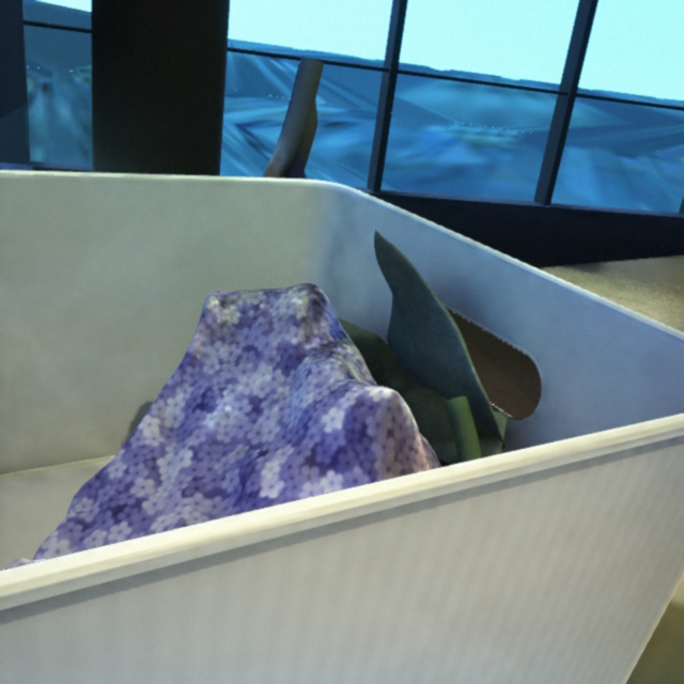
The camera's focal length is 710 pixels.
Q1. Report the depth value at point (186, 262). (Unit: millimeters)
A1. Roughly 401 mm

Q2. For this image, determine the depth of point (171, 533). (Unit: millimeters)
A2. Roughly 113 mm

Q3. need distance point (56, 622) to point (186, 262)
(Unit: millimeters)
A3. Roughly 308 mm

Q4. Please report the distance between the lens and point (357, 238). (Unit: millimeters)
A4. Roughly 412 mm

